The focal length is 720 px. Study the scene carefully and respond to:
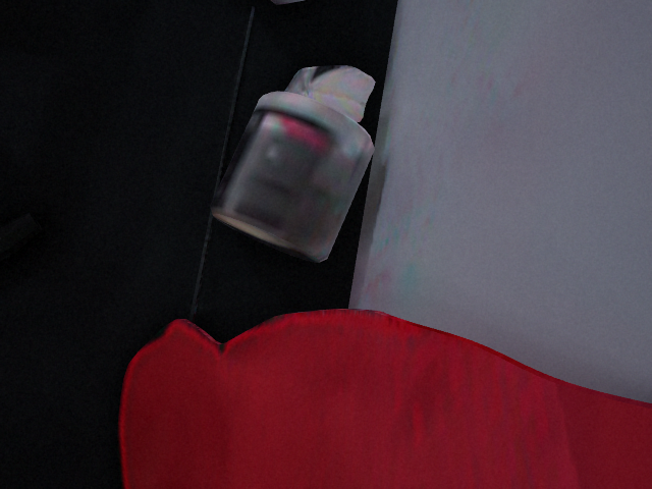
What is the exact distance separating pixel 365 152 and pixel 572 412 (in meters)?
0.24

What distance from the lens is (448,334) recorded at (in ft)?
0.64

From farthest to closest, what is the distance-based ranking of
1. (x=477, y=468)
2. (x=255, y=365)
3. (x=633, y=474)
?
1. (x=255, y=365)
2. (x=477, y=468)
3. (x=633, y=474)

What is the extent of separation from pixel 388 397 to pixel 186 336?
0.627 feet

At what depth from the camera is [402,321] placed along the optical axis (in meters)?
0.22

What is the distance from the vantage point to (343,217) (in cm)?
36.5

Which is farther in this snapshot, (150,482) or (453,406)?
(150,482)

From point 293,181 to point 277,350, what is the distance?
0.262 ft

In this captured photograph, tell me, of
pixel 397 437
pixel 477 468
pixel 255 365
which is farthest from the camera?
pixel 255 365

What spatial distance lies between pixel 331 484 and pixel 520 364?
0.11 meters

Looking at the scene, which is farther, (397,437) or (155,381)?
(155,381)

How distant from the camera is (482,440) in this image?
0.542ft

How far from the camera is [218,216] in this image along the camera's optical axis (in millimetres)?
361

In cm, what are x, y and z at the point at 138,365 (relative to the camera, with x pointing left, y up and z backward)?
(9.9, -6.4, -37.9)

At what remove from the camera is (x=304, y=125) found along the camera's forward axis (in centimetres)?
34.3

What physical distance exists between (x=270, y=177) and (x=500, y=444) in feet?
0.69

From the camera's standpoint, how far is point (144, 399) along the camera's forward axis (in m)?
0.37

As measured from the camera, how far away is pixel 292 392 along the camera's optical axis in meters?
0.30

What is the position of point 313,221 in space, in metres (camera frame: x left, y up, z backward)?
(0.006, 0.011, -0.343)

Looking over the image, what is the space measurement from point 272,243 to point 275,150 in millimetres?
58

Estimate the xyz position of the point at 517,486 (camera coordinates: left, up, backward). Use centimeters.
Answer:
(-3.8, -4.9, -14.4)

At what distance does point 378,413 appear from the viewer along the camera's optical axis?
8.49 inches

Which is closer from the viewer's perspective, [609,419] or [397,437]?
[609,419]
